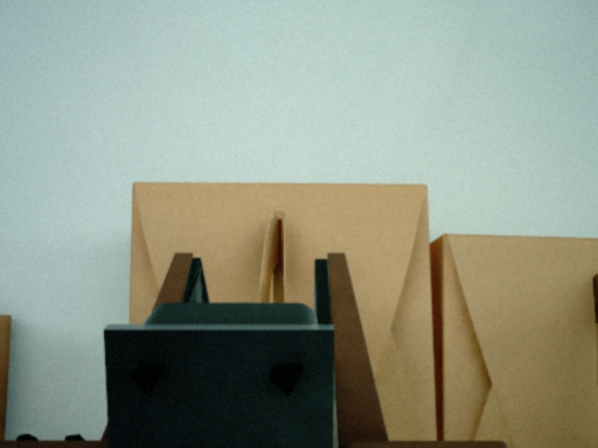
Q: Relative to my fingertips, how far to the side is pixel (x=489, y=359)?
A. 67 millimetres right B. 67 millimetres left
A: A
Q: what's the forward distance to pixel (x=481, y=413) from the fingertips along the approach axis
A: 12 millimetres
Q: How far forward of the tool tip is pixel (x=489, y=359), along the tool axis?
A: 19 millimetres
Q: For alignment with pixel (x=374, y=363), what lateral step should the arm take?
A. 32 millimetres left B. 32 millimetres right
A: B
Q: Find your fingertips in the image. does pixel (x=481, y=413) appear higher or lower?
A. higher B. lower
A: B
